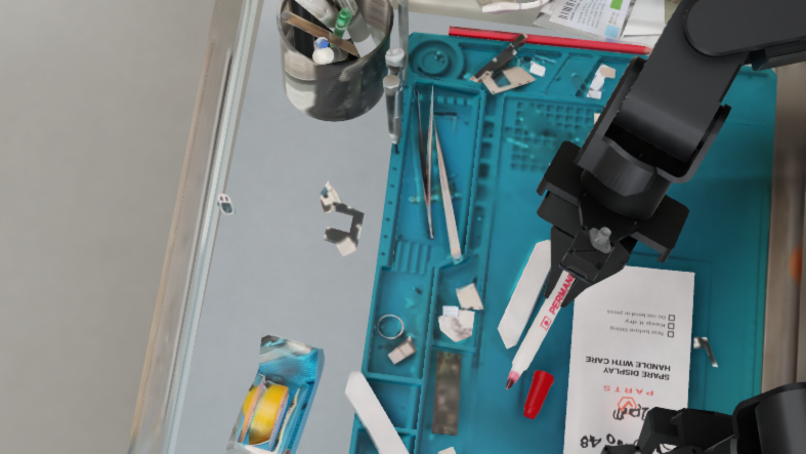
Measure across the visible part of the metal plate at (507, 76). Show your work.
True size ~ 3.5 cm
Edge pixels: (486, 86), (526, 72)
Size in pixels = sqrt((526 - 486)**2 + (86 - 72)**2) = 42 px
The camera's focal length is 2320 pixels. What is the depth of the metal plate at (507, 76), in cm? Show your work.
Depth = focal length * true size / size in pixels = 2320 * 3.5 / 42 = 193.3 cm
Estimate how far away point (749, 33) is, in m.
1.549
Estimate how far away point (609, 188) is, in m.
1.589
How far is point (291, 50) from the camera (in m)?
1.807
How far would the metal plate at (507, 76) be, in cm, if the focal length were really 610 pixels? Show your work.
Depth = focal length * true size / size in pixels = 610 * 3.5 / 42 = 50.8 cm
